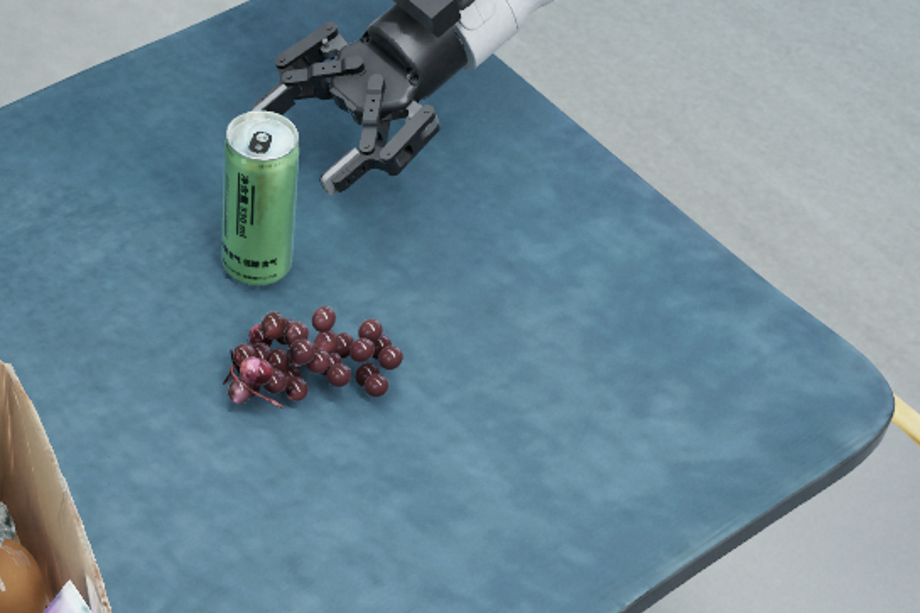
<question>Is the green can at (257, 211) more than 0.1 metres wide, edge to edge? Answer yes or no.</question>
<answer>no</answer>
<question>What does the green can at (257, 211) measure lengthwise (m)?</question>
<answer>Around 0.15 metres, longest side.</answer>
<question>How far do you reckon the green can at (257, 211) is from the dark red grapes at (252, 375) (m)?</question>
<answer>About 0.14 metres, straight-line.</answer>
